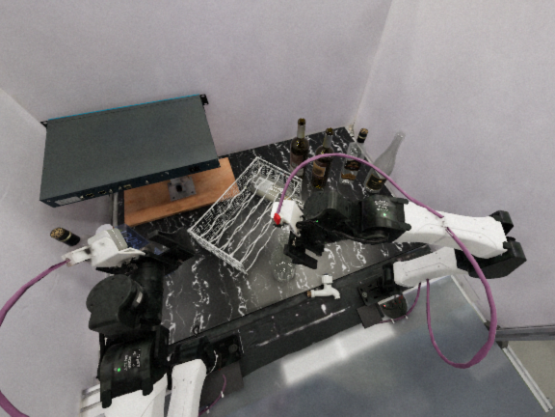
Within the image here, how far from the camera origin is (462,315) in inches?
27.53

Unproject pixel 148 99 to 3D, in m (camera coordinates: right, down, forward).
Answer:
(-0.418, -0.362, 0.807)

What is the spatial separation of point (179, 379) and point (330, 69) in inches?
42.90

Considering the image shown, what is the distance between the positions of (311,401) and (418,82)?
3.276 feet

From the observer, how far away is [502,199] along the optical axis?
20.57 inches

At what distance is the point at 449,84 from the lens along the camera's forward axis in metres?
0.571

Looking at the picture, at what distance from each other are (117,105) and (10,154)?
0.963ft

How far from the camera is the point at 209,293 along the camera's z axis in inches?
30.69

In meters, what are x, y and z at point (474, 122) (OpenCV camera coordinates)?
(0.510, -0.221, 0.529)

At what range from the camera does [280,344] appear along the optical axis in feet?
2.268

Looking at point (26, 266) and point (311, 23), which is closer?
point (26, 266)

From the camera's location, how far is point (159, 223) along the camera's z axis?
924 millimetres

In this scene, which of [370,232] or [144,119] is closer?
[370,232]

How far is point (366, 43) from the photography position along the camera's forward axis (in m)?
0.844

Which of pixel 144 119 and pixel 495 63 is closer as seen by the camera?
pixel 495 63

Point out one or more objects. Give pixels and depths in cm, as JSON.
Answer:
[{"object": "white plastic tap", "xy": [331, 291], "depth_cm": 74.1}, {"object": "dark grey network switch", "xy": [177, 141], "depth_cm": 71.2}, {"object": "clear glass bottle", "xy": [382, 162], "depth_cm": 82.2}]

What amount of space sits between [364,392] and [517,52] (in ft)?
2.933

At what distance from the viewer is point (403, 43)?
28.06 inches
